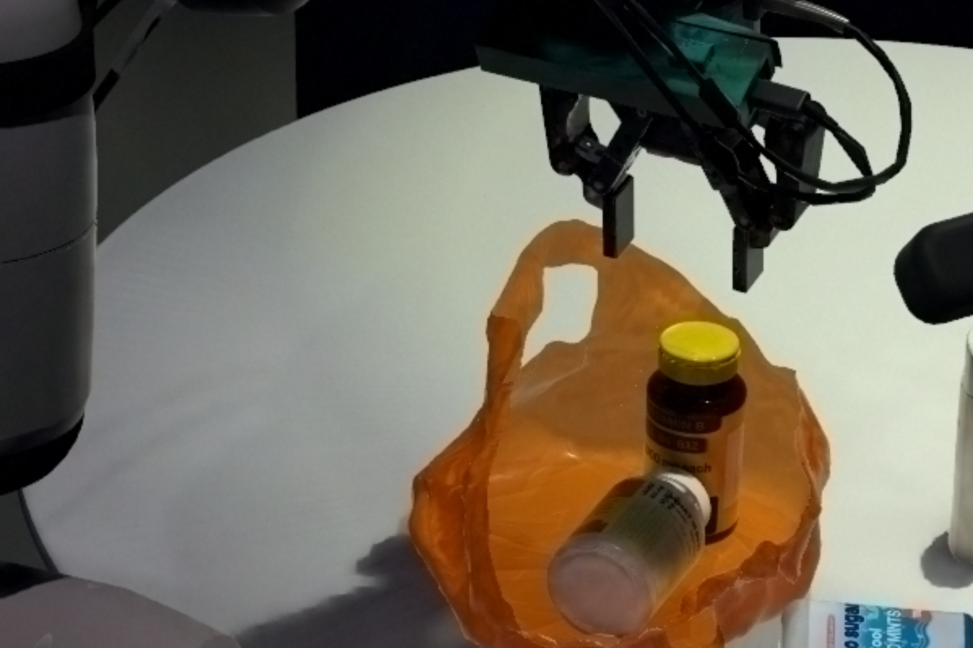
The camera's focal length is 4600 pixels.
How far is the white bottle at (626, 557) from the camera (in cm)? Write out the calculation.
True span ≈ 8.7 cm
Edge pixels: (568, 624), (683, 493)
Apparent span = sqrt((683 - 568)^2 + (624 - 493)^2) = 174 px
Depth = focal length * true span / apparent span = 4600 * 8.7 / 174 = 230.0 cm
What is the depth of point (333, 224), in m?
2.59
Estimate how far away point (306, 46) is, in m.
3.81
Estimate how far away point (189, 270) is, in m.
2.53
